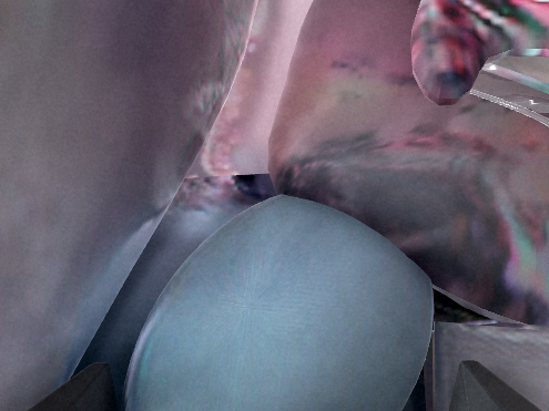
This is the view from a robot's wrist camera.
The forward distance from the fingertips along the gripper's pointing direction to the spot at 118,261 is 0.4 in.
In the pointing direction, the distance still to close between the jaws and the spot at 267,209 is 0.9 in.
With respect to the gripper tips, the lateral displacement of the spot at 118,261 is 1.2 in left.
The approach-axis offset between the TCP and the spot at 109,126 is 0.2 in.
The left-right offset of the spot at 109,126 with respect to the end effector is 1.0 in left.
